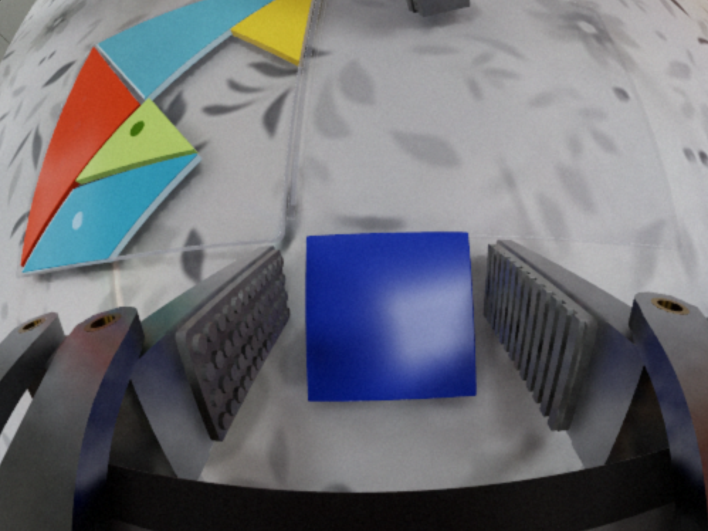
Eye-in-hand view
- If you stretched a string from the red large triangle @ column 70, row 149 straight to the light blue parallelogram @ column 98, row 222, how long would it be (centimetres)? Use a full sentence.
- From the red large triangle @ column 70, row 149 to the light blue parallelogram @ column 98, row 222 it is 5.6 centimeters.
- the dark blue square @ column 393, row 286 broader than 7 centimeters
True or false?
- False.
